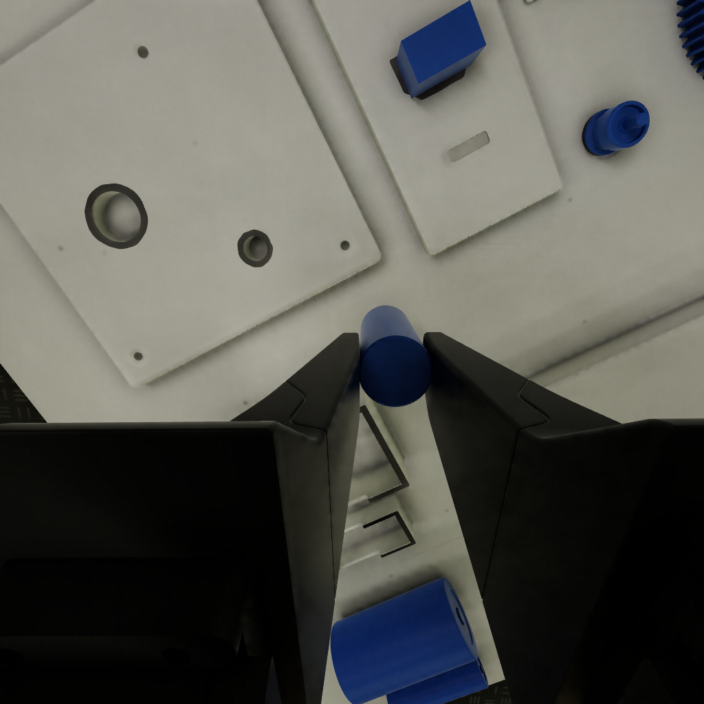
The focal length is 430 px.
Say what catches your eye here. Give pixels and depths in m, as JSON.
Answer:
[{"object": "blue peg", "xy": [393, 342], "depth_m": 0.092}, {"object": "blue thick cylinder", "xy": [380, 642], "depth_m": 0.184}]

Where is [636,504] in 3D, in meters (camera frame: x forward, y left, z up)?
(0.037, -0.025, -0.013)

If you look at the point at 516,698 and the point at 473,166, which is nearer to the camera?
the point at 516,698

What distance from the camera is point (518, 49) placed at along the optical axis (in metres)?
0.14

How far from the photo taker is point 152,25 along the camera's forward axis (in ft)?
0.44

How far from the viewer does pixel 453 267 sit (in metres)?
0.16

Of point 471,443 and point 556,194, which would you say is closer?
point 471,443

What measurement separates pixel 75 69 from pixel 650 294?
218 millimetres

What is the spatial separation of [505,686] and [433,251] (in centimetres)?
23.9

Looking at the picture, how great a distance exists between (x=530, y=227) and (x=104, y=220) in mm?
158

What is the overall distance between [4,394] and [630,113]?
0.26 m

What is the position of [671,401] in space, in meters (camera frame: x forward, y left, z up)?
(0.165, -0.122, -0.019)

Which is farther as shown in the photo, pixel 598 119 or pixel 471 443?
pixel 598 119

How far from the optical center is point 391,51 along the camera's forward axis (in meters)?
0.14

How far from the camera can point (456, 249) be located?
16.2cm

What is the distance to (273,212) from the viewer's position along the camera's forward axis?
0.493 ft

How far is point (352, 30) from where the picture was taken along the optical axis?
135 millimetres

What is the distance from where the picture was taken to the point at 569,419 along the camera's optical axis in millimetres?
60
